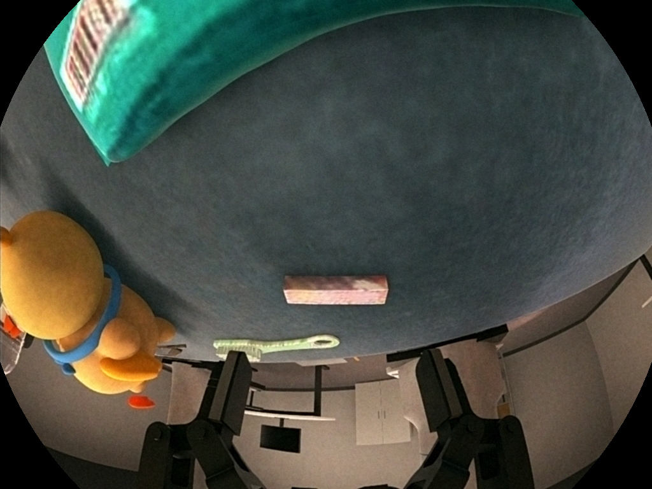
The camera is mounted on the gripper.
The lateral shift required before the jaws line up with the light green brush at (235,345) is 110 millimetres to the left.
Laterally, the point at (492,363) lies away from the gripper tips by 219 millimetres to the right.
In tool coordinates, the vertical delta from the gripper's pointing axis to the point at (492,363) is 156 millimetres down.
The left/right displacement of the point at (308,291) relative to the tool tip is 15 millimetres to the left.
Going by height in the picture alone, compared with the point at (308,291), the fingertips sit lower.
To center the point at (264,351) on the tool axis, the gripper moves 77 millimetres to the left and 134 millimetres down.
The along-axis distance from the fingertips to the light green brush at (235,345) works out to 89 millimetres.
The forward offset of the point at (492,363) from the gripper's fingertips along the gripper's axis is 60 millimetres.
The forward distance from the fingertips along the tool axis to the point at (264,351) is 92 millimetres.
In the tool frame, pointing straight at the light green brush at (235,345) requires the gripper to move down.
